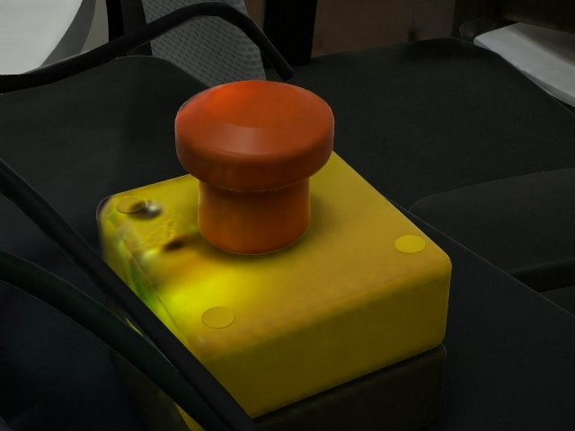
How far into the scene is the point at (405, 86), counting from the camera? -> 1290 mm.
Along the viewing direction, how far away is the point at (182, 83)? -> 525 mm.
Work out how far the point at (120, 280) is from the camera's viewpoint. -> 251 mm.
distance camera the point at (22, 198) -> 250 mm.
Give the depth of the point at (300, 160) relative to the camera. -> 300 mm.
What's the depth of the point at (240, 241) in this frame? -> 316 mm.
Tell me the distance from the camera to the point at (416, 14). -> 1731 mm.
